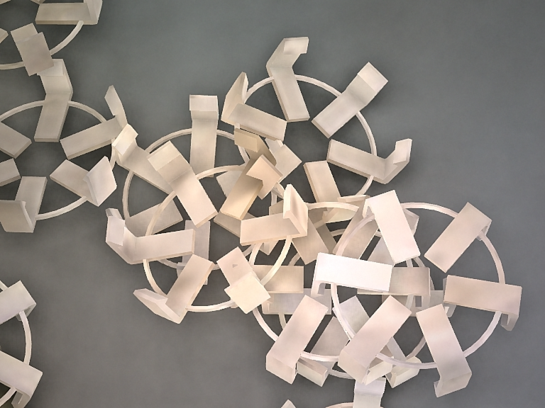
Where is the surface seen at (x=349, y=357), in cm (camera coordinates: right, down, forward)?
(2.2, 4.4, 42.9)

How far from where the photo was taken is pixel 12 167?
1.605ft

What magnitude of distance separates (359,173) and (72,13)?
0.363ft

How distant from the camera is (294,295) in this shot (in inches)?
18.97

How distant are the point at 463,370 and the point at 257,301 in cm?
6.3

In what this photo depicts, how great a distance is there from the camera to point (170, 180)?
18.88 inches

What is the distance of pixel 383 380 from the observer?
17.98 inches

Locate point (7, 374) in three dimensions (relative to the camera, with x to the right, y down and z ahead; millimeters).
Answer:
(-79, 51, 450)

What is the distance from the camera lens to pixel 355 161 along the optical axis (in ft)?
1.62

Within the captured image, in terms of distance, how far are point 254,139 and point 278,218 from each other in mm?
25

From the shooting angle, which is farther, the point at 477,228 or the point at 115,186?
the point at 115,186

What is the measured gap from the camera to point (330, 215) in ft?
1.56

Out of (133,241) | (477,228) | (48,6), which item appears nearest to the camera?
(477,228)

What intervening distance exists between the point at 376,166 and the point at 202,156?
0.06 m

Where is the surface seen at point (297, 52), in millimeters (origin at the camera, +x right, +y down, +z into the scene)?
(8, -50, 492)

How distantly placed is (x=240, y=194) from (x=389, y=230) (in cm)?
5.2

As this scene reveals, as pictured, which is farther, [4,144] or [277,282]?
[4,144]

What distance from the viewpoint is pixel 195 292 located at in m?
0.46

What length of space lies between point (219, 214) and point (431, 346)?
0.10 metres

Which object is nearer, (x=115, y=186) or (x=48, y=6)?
(x=115, y=186)

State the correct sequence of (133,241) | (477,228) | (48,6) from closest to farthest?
(477,228)
(133,241)
(48,6)

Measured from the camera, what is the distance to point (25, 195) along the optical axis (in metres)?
0.48

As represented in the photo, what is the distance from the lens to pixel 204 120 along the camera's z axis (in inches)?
19.85
